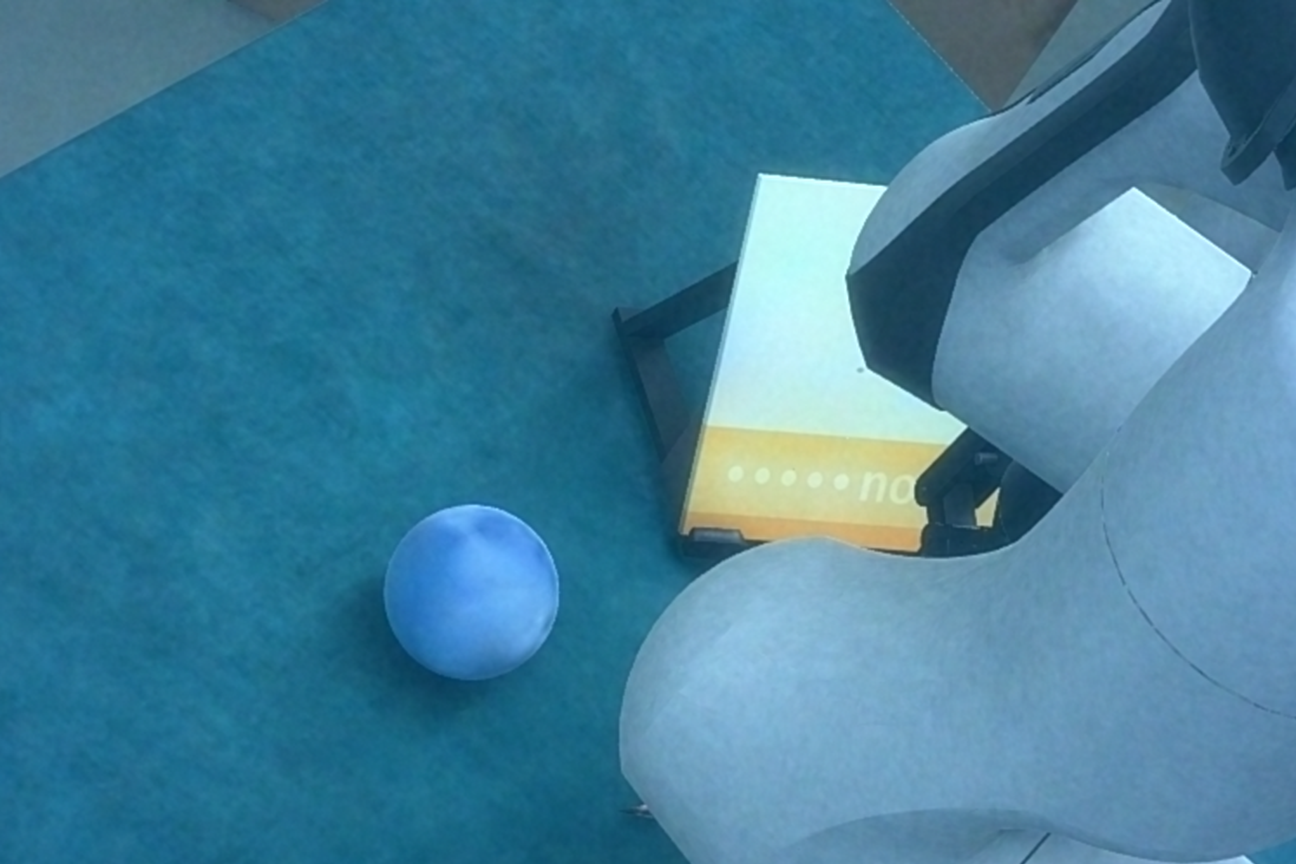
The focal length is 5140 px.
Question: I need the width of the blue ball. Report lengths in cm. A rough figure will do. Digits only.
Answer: 7

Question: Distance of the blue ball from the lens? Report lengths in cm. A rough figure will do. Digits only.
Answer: 190

